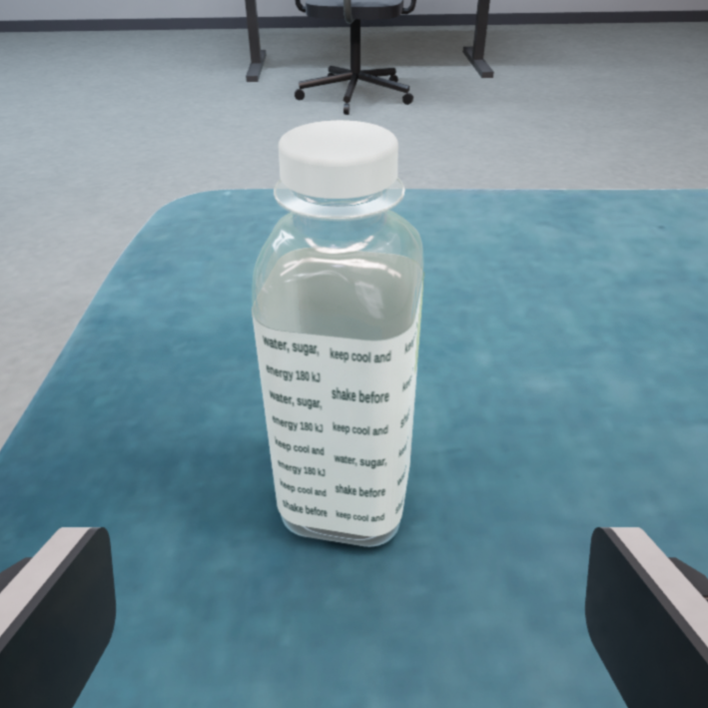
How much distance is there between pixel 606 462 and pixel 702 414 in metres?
0.076

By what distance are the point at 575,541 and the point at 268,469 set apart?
15.6 centimetres

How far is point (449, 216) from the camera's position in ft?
1.823

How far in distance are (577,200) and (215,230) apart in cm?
33.8

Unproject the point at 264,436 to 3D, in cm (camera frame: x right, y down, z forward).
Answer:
(-5.0, 4.6, 34.5)

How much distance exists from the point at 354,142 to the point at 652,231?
42.7 cm

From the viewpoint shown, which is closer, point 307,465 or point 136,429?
point 307,465

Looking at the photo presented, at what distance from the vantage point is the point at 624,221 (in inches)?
21.50

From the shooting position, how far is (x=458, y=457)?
332 mm

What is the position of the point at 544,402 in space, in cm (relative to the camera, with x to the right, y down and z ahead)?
(11.3, 2.9, 36.5)

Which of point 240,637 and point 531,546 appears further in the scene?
point 531,546

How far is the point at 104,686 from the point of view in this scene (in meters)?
0.242

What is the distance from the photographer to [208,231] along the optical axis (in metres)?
0.536

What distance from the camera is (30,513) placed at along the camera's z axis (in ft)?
1.002

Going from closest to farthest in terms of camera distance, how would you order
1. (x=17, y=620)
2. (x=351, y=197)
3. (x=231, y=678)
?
(x=17, y=620)
(x=351, y=197)
(x=231, y=678)

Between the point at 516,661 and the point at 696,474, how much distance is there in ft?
0.485

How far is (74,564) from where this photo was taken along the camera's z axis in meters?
0.096

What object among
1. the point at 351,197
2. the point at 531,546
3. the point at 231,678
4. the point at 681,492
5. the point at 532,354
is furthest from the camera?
the point at 532,354

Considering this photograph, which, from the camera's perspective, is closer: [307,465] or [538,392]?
[307,465]

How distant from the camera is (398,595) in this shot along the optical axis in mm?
271

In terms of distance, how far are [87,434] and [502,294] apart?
11.67 inches

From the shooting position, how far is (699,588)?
0.312 feet

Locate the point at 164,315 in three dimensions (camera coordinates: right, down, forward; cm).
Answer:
(-13.5, -2.8, 43.7)
